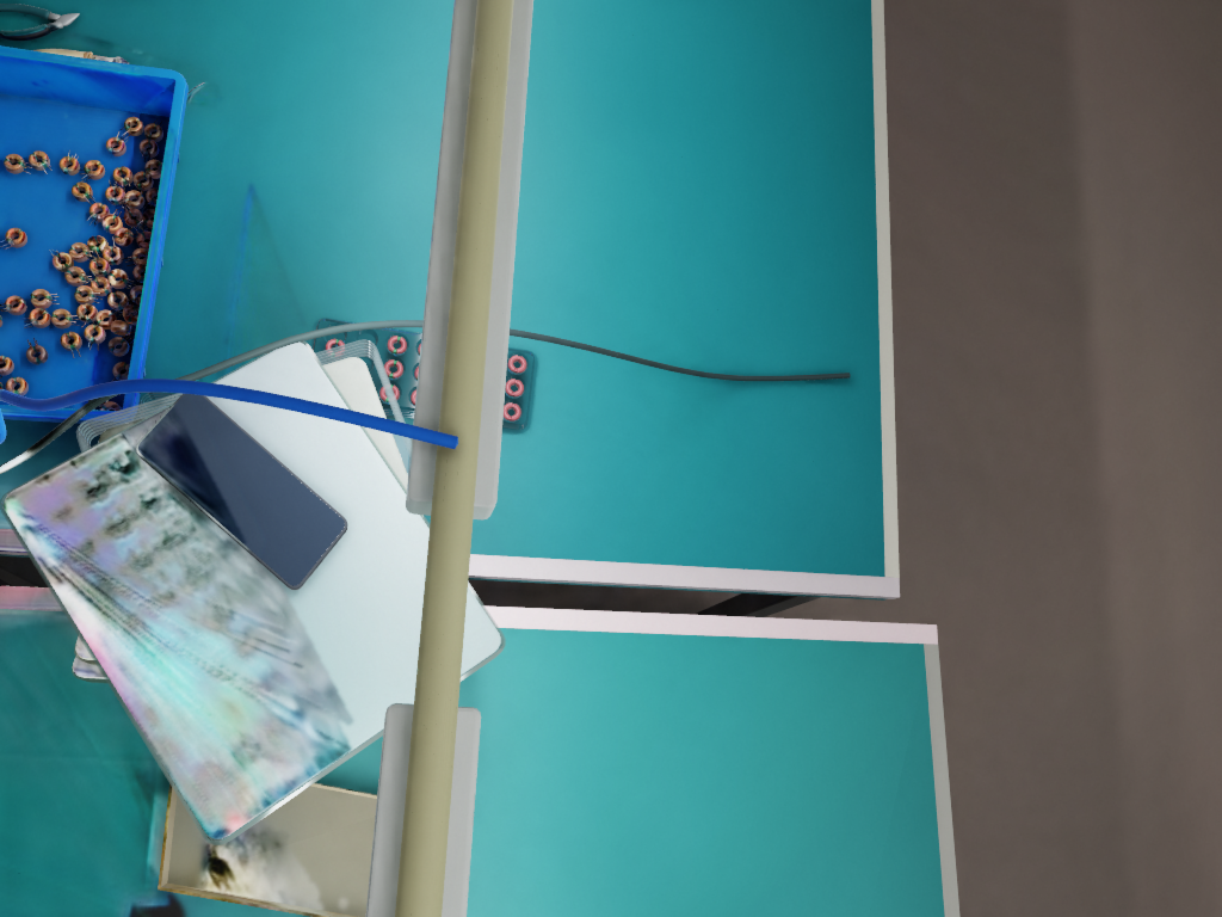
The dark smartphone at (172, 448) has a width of 80 millimeters.
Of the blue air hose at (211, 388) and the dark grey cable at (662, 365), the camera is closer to the blue air hose.
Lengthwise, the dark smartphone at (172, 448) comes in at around 202 millimeters.
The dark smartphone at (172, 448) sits 995 millimeters from the camera.
